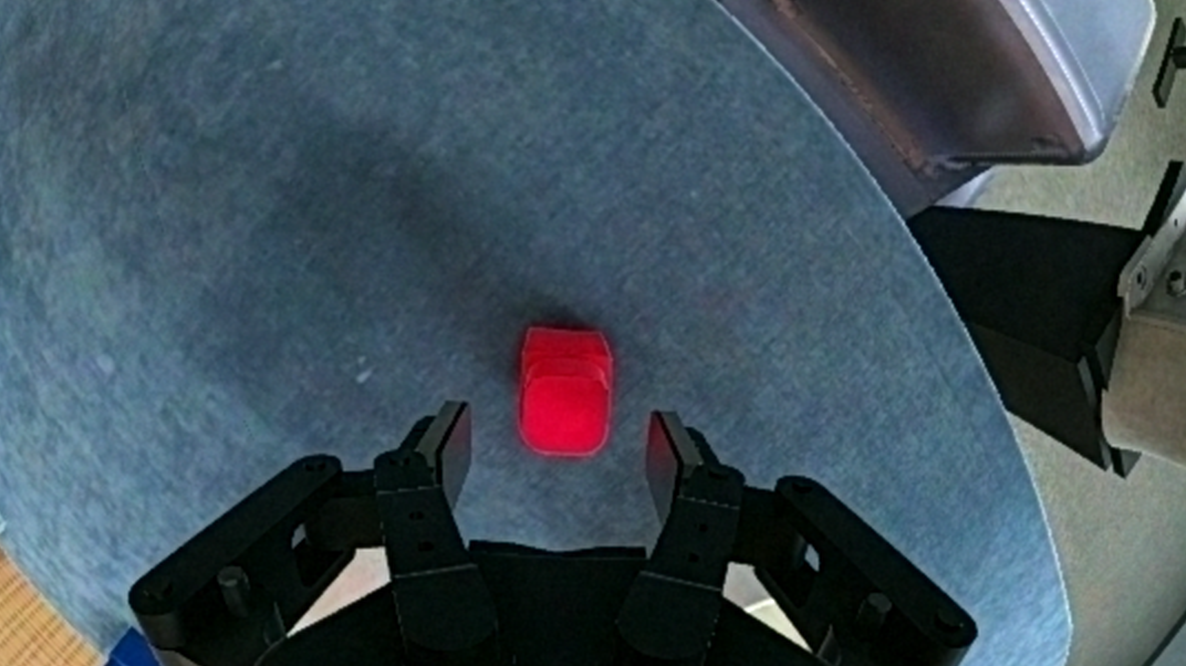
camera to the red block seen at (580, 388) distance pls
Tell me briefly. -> I'd estimate 16.9 centimeters.
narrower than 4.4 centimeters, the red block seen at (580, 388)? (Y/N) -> Y
